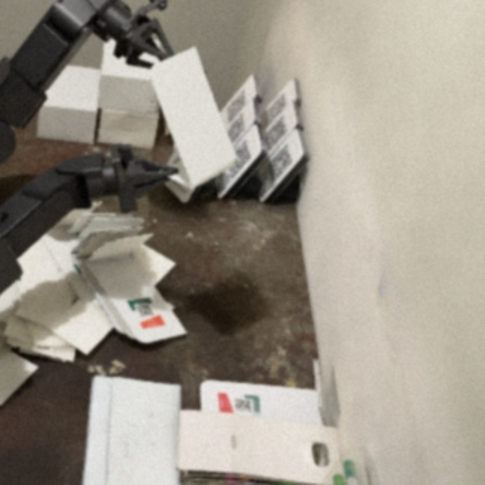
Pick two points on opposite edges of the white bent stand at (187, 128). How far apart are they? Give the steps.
True span ≈ 20.3 cm
Edge pixels: (162, 61), (207, 179)
Apparent span = √((207 - 162)² + (179 - 61)²) = 126 px
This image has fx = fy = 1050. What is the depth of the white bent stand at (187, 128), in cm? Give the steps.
Distance from the camera = focal length × true span / apparent span = 1050 × 20.3 / 126 = 169.2 cm
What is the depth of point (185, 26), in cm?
335.5
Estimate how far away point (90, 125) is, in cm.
224.1
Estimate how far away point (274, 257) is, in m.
2.05
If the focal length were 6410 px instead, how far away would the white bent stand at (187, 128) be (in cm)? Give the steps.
Distance from the camera = focal length × true span / apparent span = 6410 × 20.3 / 126 = 1032.7 cm
